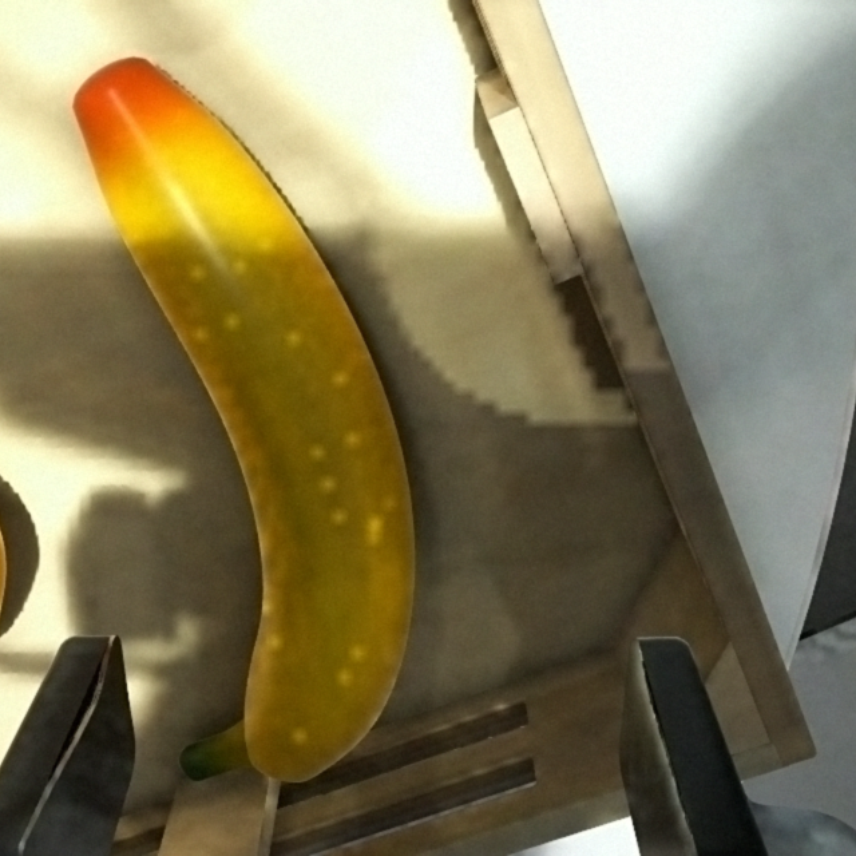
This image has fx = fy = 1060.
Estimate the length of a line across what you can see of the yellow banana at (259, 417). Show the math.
Real span ≈ 15.1 cm
Endpoints: (210, 113), (318, 774)
Span in the image = sqrt((318 - 210)^2 + (774 - 113)^2) = 670 px
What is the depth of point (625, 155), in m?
0.226
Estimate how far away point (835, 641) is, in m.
1.161
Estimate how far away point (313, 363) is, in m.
0.209
